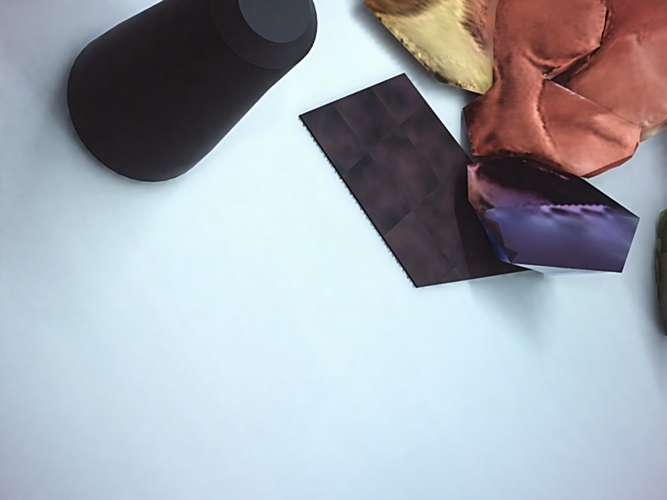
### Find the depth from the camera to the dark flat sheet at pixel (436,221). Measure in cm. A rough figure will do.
104

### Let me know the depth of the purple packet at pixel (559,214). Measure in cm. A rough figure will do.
103

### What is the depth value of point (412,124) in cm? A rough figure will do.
105

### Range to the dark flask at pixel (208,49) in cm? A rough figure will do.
83

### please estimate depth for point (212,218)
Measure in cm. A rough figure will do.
96

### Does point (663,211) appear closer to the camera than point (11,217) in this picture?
no

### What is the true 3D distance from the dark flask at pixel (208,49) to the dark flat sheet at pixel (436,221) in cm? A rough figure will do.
26

